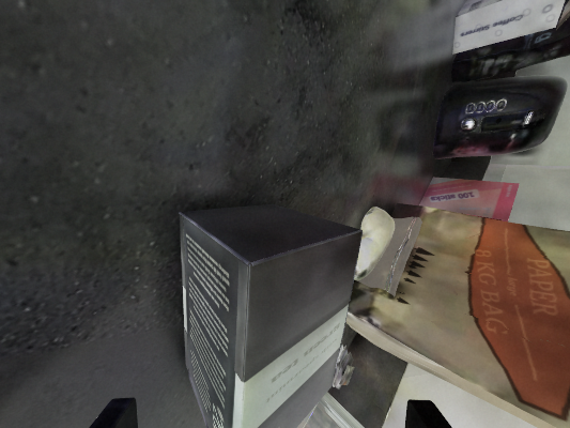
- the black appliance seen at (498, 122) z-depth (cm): 44
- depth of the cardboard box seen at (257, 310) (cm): 8
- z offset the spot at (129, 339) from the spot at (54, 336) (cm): 3
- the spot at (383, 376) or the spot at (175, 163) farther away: spot at (383, 376)
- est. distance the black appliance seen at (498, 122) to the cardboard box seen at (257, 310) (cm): 63
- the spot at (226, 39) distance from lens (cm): 13
